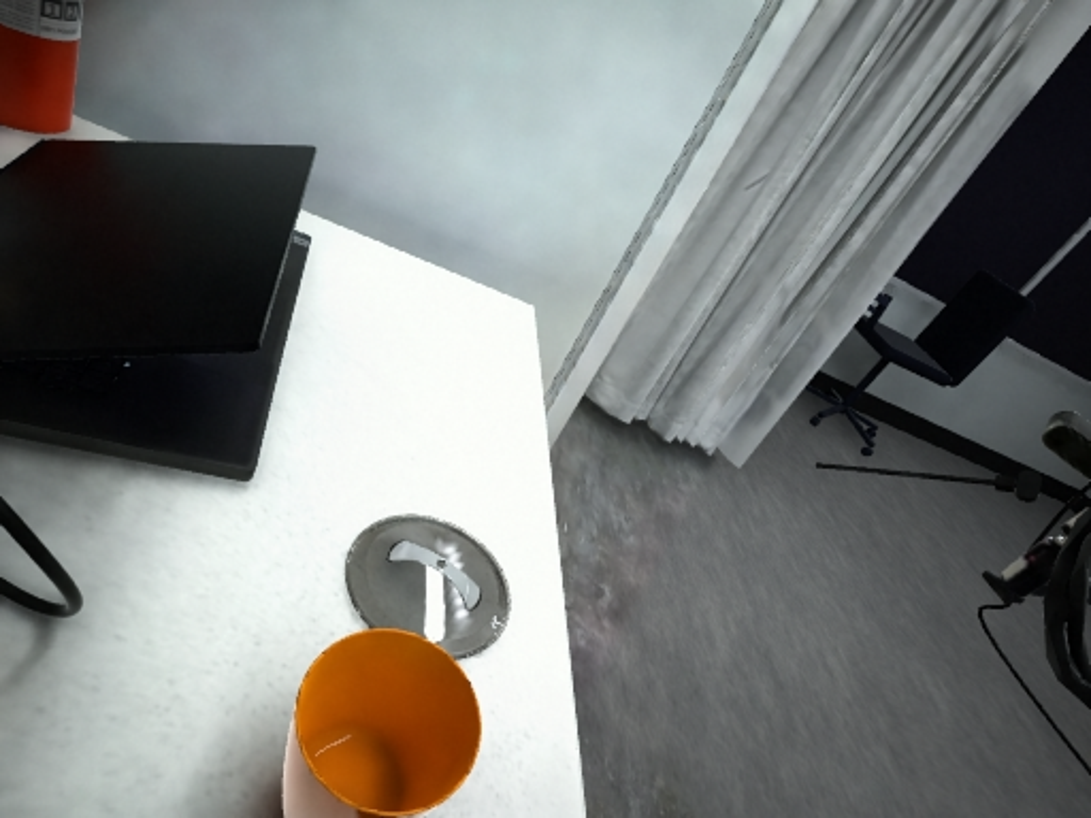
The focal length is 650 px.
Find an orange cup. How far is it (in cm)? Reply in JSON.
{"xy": [422, 718], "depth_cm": 30.9}
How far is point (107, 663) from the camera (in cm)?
30.5
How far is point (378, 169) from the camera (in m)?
0.804
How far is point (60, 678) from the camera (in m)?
0.291
